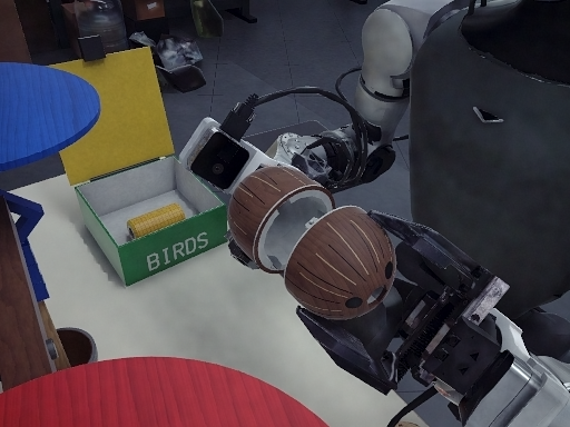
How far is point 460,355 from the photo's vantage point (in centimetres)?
27.2

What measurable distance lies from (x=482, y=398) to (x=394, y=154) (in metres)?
0.44

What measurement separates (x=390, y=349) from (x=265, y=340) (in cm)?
101.7

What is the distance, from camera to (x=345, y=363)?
0.29 meters

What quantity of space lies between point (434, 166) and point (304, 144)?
0.15 meters

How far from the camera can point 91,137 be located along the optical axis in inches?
24.57

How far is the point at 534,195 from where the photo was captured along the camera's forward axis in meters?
0.38

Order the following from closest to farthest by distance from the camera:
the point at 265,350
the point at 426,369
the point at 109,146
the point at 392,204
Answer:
the point at 426,369 → the point at 265,350 → the point at 109,146 → the point at 392,204

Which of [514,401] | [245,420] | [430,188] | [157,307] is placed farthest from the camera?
[157,307]

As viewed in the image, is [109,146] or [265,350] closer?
[265,350]

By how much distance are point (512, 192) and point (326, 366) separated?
255 mm

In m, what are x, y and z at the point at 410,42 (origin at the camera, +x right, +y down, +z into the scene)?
(0.120, -0.163, 0.457)

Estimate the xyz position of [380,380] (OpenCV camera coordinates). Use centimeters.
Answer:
(5.8, 10.2, 29.0)

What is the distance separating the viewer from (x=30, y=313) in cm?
20.5

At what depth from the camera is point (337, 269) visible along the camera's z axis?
26.1 centimetres

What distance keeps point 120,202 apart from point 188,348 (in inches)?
10.43

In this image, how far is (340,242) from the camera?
26.4 cm

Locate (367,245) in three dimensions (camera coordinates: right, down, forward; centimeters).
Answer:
(4.6, 1.8, 26.6)

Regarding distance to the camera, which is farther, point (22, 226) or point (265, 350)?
point (265, 350)

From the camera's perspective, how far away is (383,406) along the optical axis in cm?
47.1

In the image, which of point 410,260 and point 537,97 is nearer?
point 537,97

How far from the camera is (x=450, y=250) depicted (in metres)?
0.28
